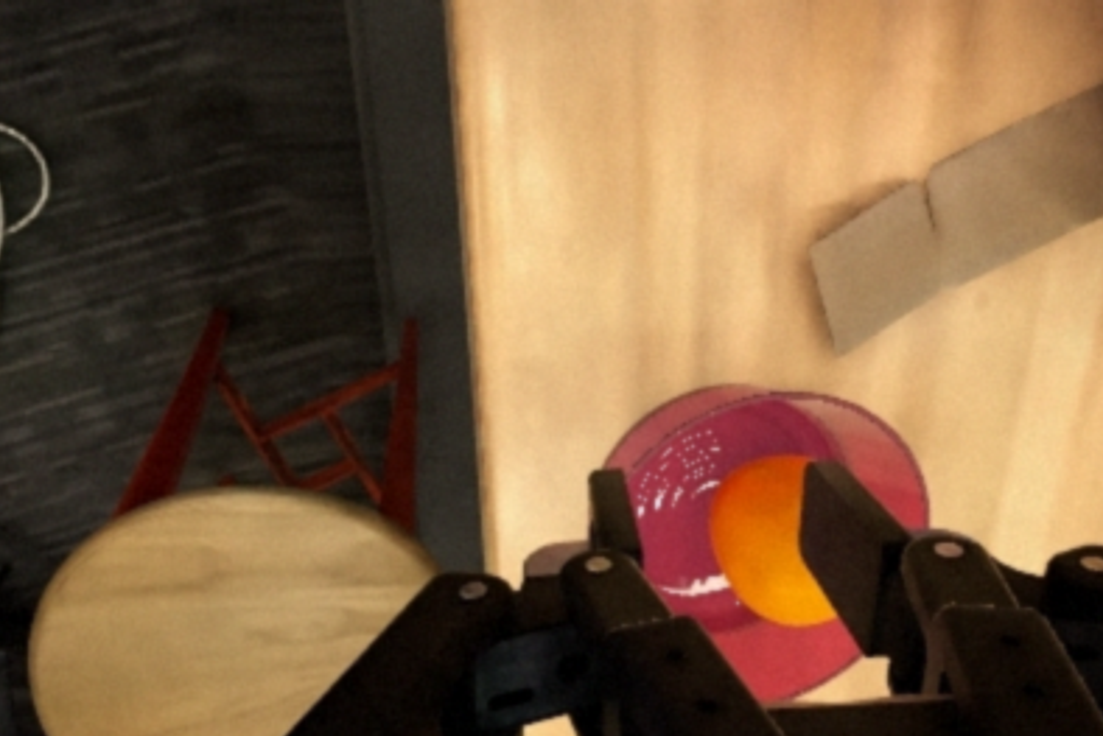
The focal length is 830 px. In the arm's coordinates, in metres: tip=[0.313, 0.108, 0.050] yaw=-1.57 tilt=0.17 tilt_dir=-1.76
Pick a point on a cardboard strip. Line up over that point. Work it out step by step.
Cardboard strip: pixel (1006, 202)
Where the gripper would land: (579, 345)
Error right in the picture ≈ 0.153 m
Error up in the picture ≈ 0.037 m
Picture right, in the arm's axes = (cos(yaw), sin(yaw)) = (cos(-1.57), sin(-1.57)) = (0.001, -1.000)
Picture up, in the arm's axes = (-sin(yaw), cos(yaw)) = (1.000, 0.001)
Move = error right × picture right + error up × picture up = 0.153 × (0.001, -1.000) + 0.037 × (1.000, 0.001) = (0.037, -0.153) m
Target = tip + move = (0.313, 0.108) + (0.037, -0.153) = (0.350, -0.045) m
Length of the move = √(0.037² + (-0.153)²) = 0.157 m
Lined up to begin with (within 0.02 m)? 0.157 ≥ 0.02, so no
